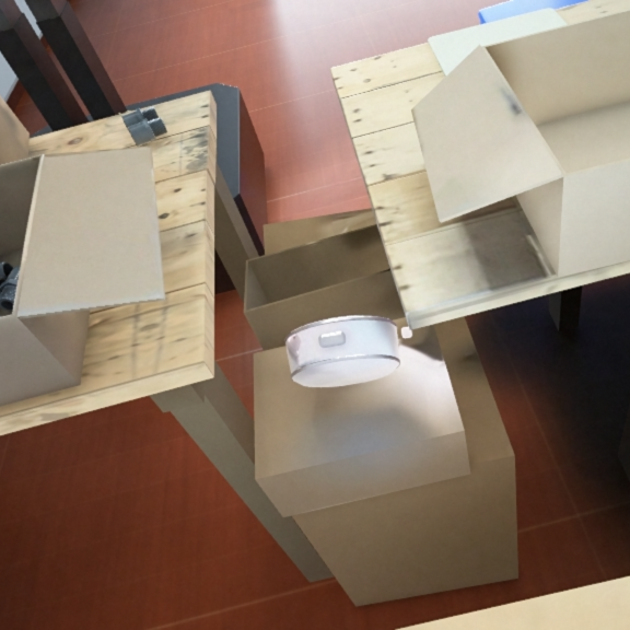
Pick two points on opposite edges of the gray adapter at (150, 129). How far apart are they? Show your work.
Actual size ≈ 4.3 cm
Edge pixels: (132, 138), (164, 123)
Size in pixels = √((164 − 132)² + (138 − 123)²) = 35 px
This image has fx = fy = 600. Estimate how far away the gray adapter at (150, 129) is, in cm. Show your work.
Depth = focal length × actual size / size in pixels = 600 × 4.3 / 35 = 73.7 cm
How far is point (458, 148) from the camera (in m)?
0.517
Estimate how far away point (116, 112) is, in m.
1.336
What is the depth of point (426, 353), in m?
0.634
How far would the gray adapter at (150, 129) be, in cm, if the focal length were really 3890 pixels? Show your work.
Depth = focal length × actual size / size in pixels = 3890 × 4.3 / 35 = 477.9 cm
